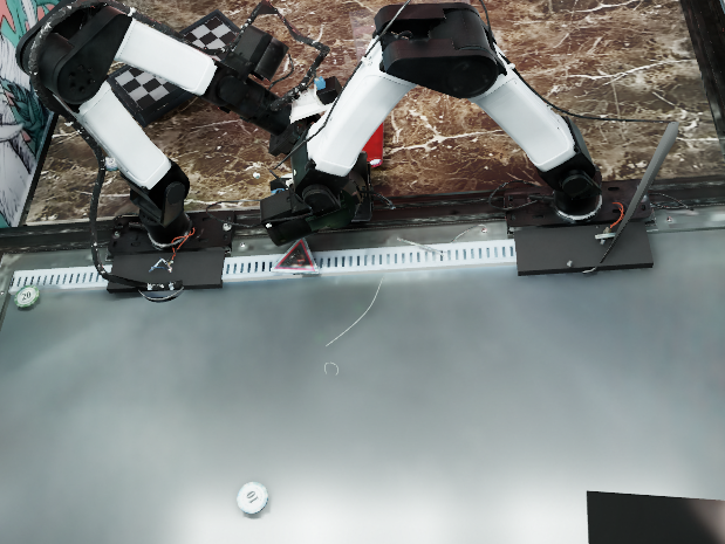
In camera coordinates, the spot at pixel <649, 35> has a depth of 1.38 meters.
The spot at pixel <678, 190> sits 1.21 meters from the camera.
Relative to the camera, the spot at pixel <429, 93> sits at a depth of 1.38 meters.
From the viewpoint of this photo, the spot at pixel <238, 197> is 1.32 meters away.
